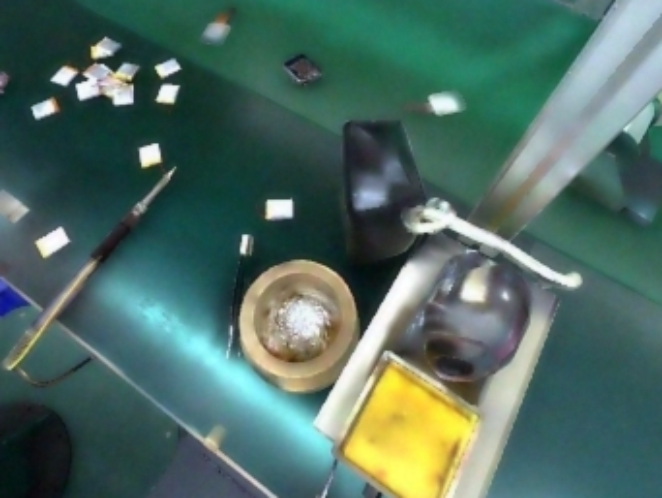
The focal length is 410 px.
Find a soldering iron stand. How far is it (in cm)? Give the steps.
Pixel: (467, 312)
Edge pixels: (383, 493), (487, 258)
Size in pixels = √((487 - 383)² + (493 - 258)²) = 257 px
True size ≈ 14.8 cm
Distance from the camera = focal length · true size / size in pixels = 410 · 14.8 / 257 = 23.6 cm
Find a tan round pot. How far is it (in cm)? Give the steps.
Pixel: (297, 349)
Edge pixels: (300, 260), (300, 392)
Size in pixels = 392 - 260 = 132 px
True size ≈ 10.8 cm
Distance from the camera = focal length · true size / size in pixels = 410 · 10.8 / 132 = 33.5 cm
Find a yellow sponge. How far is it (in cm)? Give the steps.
Pixel: (413, 438)
Edge pixels: (362, 412), (458, 465)
Size in pixels = √((458 - 362)² + (465 - 412)²) = 110 px
True size ≈ 6.1 cm
Distance from the camera = focal length · true size / size in pixels = 410 · 6.1 / 110 = 22.7 cm
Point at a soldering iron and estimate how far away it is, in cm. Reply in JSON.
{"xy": [43, 324], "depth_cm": 37.4}
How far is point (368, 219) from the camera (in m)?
0.323
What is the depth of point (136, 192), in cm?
44.9
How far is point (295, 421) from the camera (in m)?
0.347
